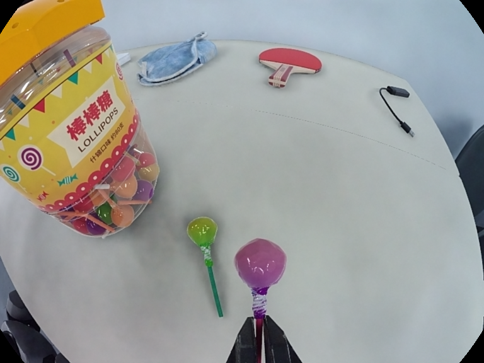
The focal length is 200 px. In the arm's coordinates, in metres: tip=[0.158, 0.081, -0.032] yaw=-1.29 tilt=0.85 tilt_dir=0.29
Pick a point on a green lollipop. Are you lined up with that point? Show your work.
Green lollipop: at (204, 228)
Where the gripper would land if lowered vertically: (254, 311)
Offset right in the picture ≈ -0.041 m
Offset up in the picture ≈ 0.068 m
Picture right, in the arm's axes = (cos(yaw), sin(yaw)) = (cos(-1.29), sin(-1.29)) = (0.277, -0.961)
Picture up, in the arm's axes = (-sin(yaw), cos(yaw)) = (0.961, 0.277)
Move = offset right · picture right + offset up · picture up = -0.041 · (0.277, -0.961) + 0.068 · (0.961, 0.277) = (0.054, 0.058) m
New position = tip + move = (0.158, 0.081) + (0.054, 0.058) = (0.212, 0.139) m
Distance to move = √(0.054² + 0.058²) = 0.079 m
Lined up (within 0.02 m)? 0.079 ≥ 0.02, so no
